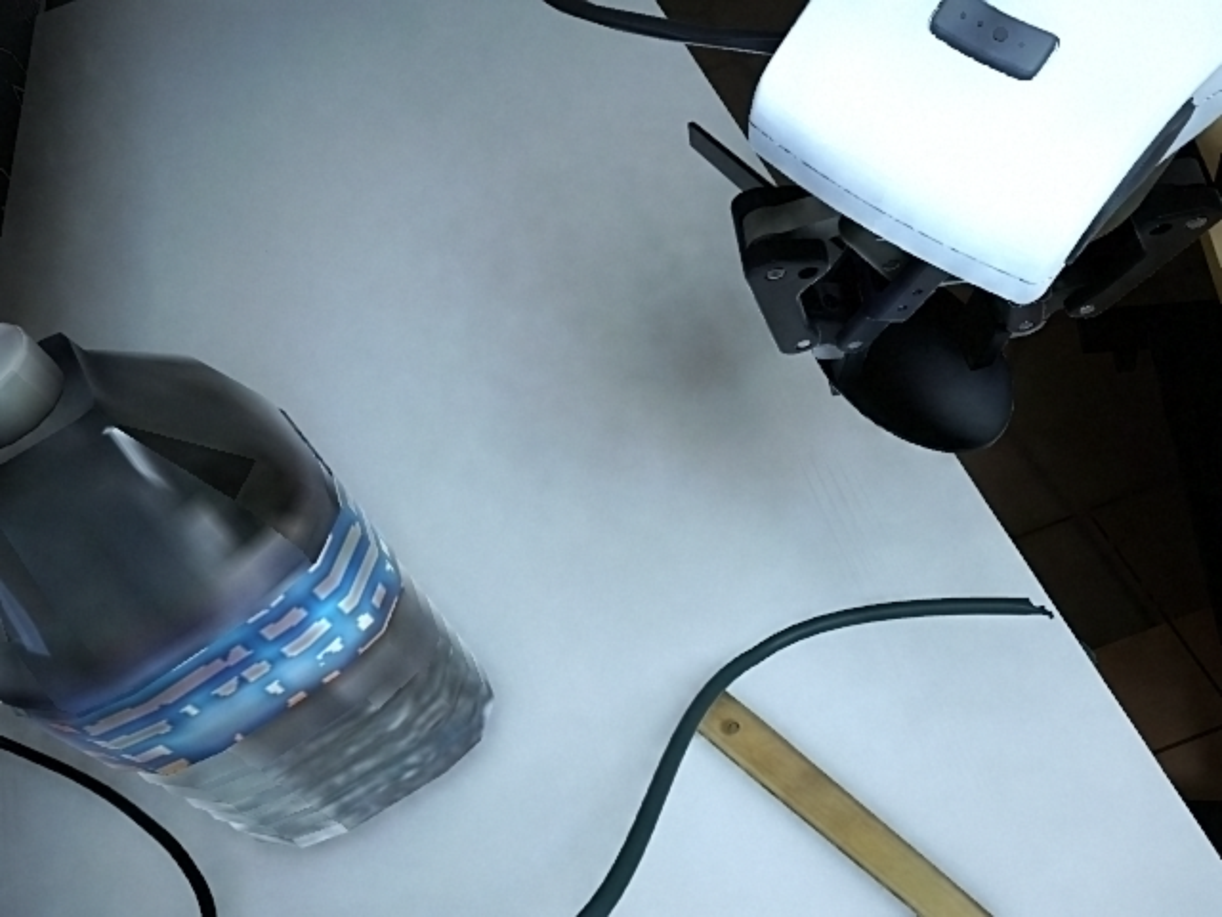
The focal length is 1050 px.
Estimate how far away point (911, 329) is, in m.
0.401
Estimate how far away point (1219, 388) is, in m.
1.534
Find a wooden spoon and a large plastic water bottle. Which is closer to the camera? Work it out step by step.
Wooden spoon: pixel (776, 767), depth ≈ 51.0 cm
Large plastic water bottle: pixel (218, 583), depth ≈ 38.9 cm
Compare the depths: 38.9 < 51.0
Closer to the camera: large plastic water bottle
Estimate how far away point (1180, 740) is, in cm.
139.7
